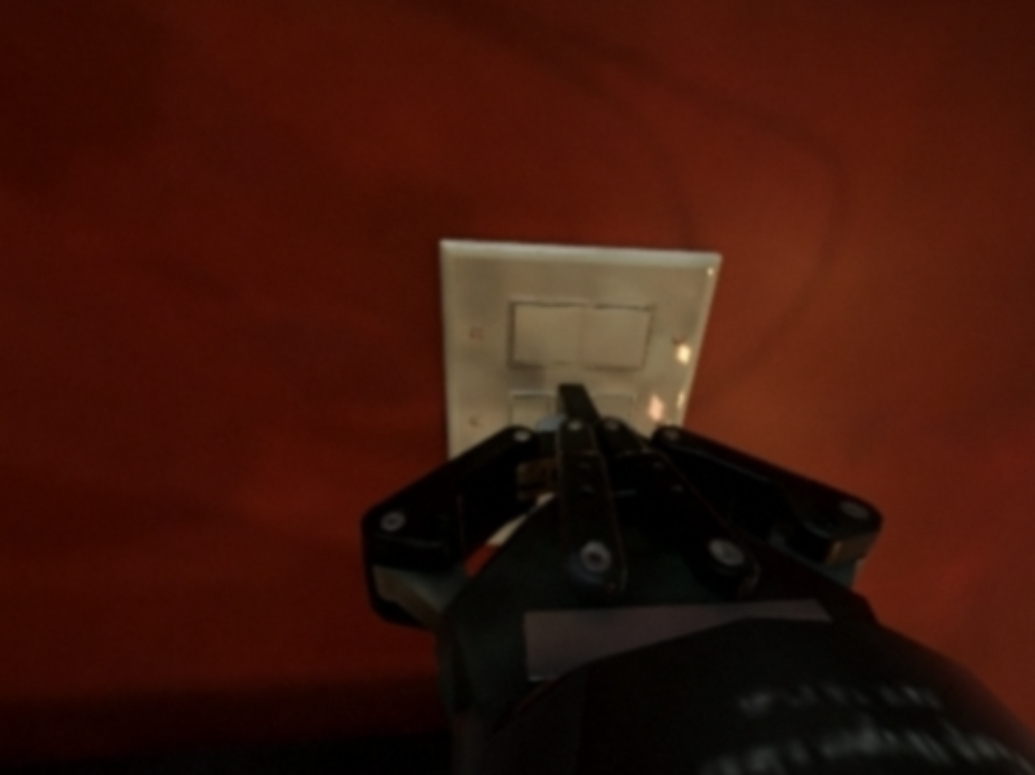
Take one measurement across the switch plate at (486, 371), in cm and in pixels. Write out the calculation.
Actual span ≈ 12.1 cm
Opposite edges: (443, 350), (698, 350)
Span in the image = 698 − 443 = 255 px
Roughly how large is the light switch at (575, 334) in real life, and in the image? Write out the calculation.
Actual span ≈ 5.9 cm
Opposite edges: (514, 332), (644, 338)
Span in the image = √((644 − 514)² + (338 − 332)²) = 130 px
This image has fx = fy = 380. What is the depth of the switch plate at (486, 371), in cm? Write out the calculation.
Depth = focal length × actual span / span in the image = 380 × 12.1 / 255 = 18.0 cm
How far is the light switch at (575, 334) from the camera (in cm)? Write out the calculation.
Depth = focal length × actual span / span in the image = 380 × 5.9 / 130 = 17.2 cm
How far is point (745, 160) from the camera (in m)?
0.160
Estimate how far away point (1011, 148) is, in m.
0.167
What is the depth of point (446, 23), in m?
0.135
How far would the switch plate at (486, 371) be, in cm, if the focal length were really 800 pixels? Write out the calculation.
Depth = focal length × actual span / span in the image = 800 × 12.1 / 255 = 38.0 cm
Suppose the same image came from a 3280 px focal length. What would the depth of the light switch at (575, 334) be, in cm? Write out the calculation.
Depth = focal length × actual span / span in the image = 3280 × 5.9 / 130 = 148.9 cm
